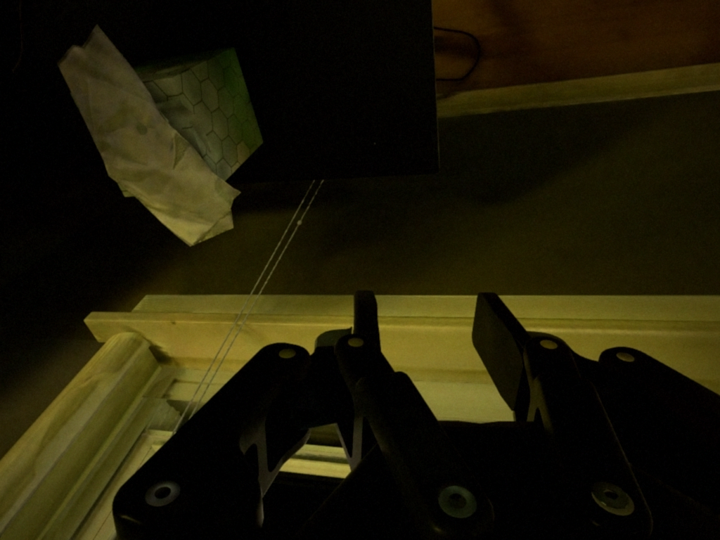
Question: In this picture, how far from the camera is the crumpled tissue near (105,102)?
(A) 117.3cm
(B) 200.1cm
(C) 68.7cm
(D) 40.3cm
Answer: (D)

Question: Which lies at the greater depth: pixel (676,57) or pixel (274,446)?
(A) pixel (676,57)
(B) pixel (274,446)
Answer: (A)

Question: Which lies at a shorter distance from the camera: pixel (224,391) or pixel (323,306)?
(A) pixel (224,391)
(B) pixel (323,306)
Answer: (A)

Question: Camera-wise, pixel (445,27) or pixel (503,300), which is closer?
(A) pixel (445,27)
(B) pixel (503,300)
Answer: (B)

Question: Along the viewing direction, how far away is pixel (540,86)?
(A) 102.8cm
(B) 154.9cm
Answer: (A)

Question: dist pixel (503,300) to the crumpled tissue near (105,102)?
(A) 70.0cm
(B) 188.1cm
(C) 42.7cm
(D) 114.8cm
Answer: (C)

